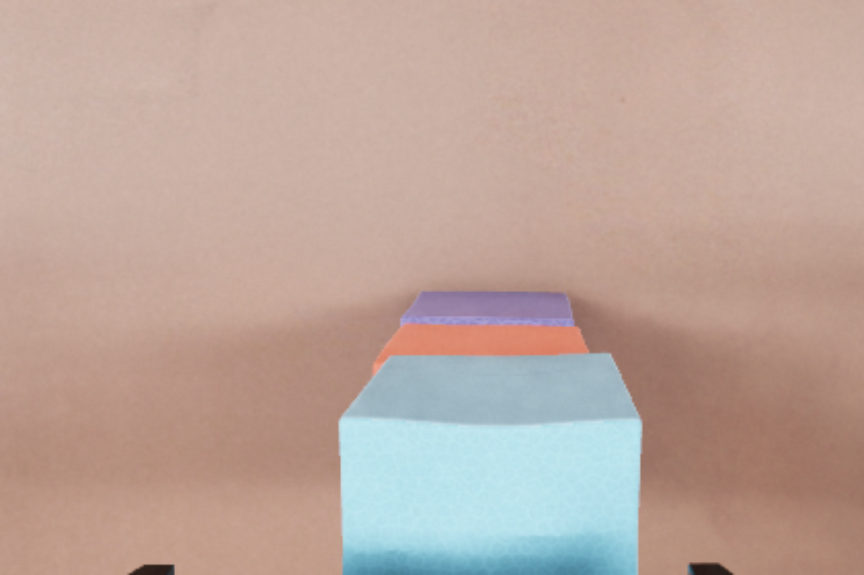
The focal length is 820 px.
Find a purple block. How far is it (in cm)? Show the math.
Location: (446, 307)
Endpoints: (408, 309), (570, 309)
Size in the image = 570 − 408 = 162 px
Actual size ≈ 5.9 cm
Distance = focal length × actual size / size in the image = 820 × 5.9 / 162 = 29.9 cm
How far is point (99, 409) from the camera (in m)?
0.350
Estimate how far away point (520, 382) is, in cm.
19.3
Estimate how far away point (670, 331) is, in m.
0.339
